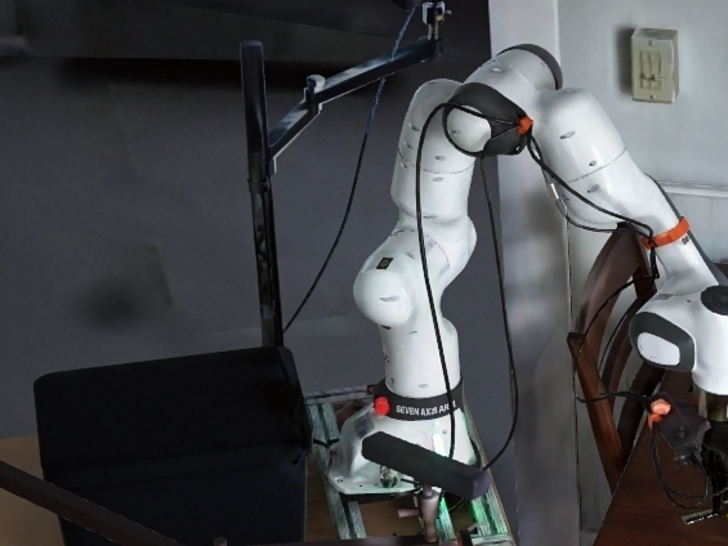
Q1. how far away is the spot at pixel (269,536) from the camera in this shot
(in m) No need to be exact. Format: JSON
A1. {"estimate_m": 4.3}

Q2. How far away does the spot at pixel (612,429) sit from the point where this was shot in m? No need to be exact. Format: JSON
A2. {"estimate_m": 4.6}

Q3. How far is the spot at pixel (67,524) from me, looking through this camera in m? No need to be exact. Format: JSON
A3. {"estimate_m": 4.3}

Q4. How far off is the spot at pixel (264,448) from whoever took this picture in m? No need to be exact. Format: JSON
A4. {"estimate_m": 4.2}

